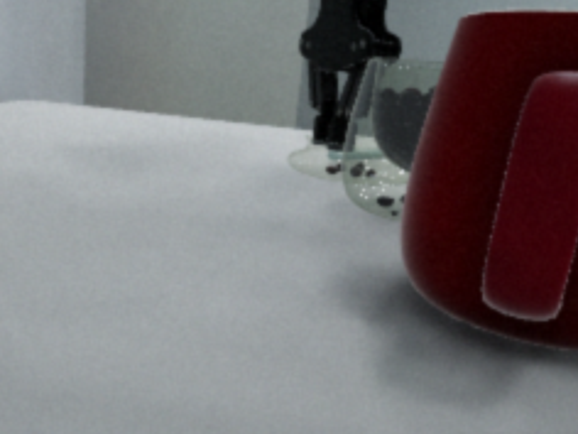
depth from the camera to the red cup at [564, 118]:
121 millimetres
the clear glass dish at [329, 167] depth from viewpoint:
399 millimetres
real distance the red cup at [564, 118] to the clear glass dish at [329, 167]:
280 millimetres
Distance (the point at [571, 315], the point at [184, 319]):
100 millimetres
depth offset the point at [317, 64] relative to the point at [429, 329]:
259 millimetres
